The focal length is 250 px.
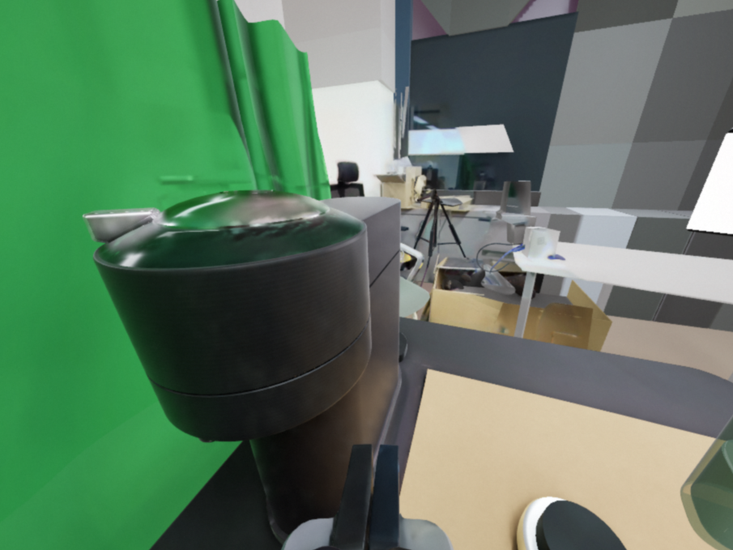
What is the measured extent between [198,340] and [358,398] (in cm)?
15.4

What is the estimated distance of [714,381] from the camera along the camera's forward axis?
1.207 ft

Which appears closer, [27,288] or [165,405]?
[165,405]

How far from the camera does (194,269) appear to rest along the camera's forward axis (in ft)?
0.315

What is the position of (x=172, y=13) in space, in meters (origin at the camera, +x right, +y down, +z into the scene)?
(-0.208, -0.285, 0.278)

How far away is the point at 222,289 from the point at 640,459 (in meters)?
0.470

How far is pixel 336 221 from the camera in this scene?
13.9 centimetres

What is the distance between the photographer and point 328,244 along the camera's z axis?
0.119 metres

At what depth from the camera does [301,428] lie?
18.5 centimetres

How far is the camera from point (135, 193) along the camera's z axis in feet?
0.948

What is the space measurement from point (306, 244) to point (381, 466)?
8.7 centimetres

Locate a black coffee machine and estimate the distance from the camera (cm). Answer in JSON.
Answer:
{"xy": [317, 293], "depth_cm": 11.8}

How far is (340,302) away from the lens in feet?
0.429

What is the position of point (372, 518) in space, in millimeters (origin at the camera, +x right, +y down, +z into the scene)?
(2, 59, 62)

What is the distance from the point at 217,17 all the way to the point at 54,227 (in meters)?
0.311

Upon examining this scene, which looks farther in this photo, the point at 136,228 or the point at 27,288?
the point at 27,288

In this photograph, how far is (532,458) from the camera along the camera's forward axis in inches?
11.37

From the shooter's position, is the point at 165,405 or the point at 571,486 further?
the point at 571,486
